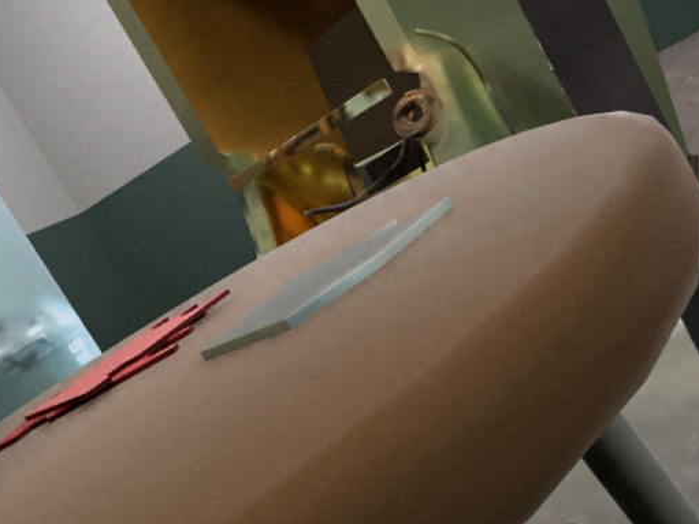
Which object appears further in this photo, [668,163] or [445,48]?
[445,48]

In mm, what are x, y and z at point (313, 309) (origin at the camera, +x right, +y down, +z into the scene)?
(-9, 12, 167)

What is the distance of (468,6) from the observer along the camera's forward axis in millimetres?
1296

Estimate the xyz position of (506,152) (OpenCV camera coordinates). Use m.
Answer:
(0.055, -0.038, 0.242)

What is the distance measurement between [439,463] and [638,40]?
1.79 metres

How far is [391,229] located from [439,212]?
0.049ft

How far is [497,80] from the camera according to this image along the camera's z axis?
3.966ft

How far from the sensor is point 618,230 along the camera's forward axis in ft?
0.38

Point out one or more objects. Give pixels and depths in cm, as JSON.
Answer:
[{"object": "blue-grey component", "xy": [345, 274], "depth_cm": 17.5}, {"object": "red component", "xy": [163, 330], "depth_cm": 26.6}]

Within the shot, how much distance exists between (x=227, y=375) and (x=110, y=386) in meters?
0.09

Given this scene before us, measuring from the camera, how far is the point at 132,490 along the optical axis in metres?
0.12

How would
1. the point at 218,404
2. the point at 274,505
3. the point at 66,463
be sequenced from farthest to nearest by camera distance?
the point at 66,463 → the point at 218,404 → the point at 274,505

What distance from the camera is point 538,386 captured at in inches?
3.74

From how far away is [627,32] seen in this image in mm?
1624

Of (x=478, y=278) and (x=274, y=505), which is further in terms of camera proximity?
(x=478, y=278)

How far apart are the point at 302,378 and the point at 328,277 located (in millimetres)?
64

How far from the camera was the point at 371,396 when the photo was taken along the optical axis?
0.10 m

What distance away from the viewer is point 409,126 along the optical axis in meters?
1.13
